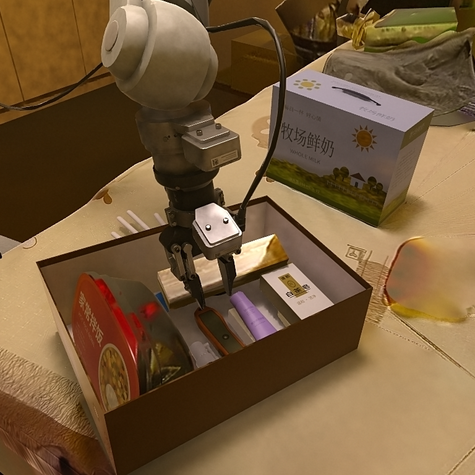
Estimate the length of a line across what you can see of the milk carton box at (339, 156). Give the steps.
Actual size ≈ 23.3 cm
Endpoints: (324, 202), (363, 86)
Size in the image = √((363 − 324)² + (202 − 86)²) = 122 px
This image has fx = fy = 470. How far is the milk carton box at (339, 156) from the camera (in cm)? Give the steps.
Depth = focal length × actual size / size in the image = 470 × 23.3 / 122 = 89.8 cm
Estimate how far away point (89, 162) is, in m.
2.073
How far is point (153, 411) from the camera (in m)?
0.464
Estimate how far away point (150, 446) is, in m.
0.492
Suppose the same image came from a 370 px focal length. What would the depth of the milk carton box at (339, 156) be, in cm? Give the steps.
Depth = focal length × actual size / size in the image = 370 × 23.3 / 122 = 70.7 cm
